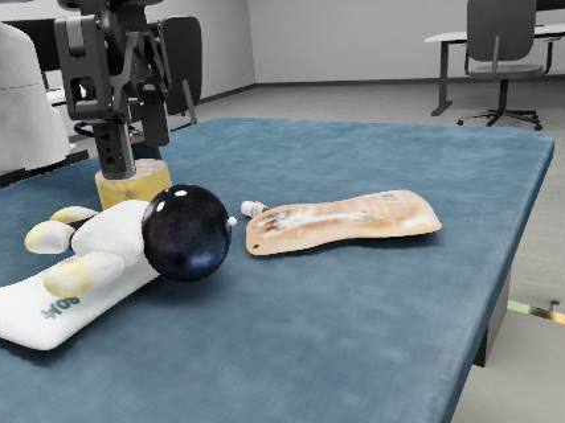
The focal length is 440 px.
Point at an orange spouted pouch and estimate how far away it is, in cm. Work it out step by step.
Position in the image: (322, 217)
Endpoints: (246, 233), (432, 208)
Size in pixels = √((432 − 246)² + (233 − 208)²) = 188 px
Physical size ≈ 18.4 cm
Distance = focal length × physical size ÷ size in pixels = 440 × 18.4 ÷ 188 = 43.1 cm
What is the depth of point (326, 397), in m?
0.25
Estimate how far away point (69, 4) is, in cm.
28.9
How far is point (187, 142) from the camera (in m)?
0.89
